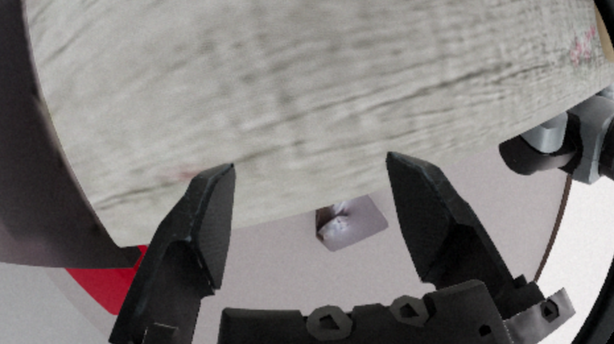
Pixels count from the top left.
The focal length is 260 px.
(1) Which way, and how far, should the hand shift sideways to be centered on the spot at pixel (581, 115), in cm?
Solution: 38.9 cm right
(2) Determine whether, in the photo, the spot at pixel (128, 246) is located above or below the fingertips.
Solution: below
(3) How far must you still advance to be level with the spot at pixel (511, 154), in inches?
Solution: about 5.2 in
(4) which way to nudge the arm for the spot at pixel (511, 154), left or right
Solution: right
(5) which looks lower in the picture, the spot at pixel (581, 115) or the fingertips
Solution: the fingertips
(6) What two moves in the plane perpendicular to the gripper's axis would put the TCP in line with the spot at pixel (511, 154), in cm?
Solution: 30.2 cm right, then 8.9 cm down
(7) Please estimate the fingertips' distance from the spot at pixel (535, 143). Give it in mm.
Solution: about 321 mm
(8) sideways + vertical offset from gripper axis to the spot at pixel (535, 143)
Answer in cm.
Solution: 30.0 cm right, then 5.2 cm down
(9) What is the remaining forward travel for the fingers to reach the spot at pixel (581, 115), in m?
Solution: about 0.087 m
